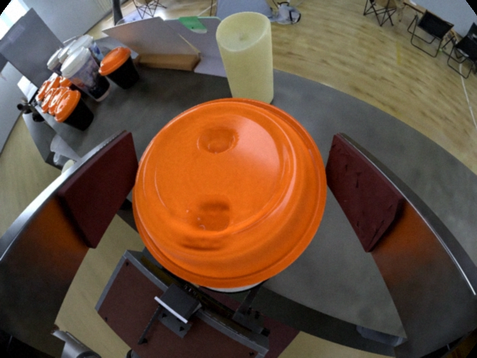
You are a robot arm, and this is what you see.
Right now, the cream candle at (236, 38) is 22.7 cm from the gripper tips.
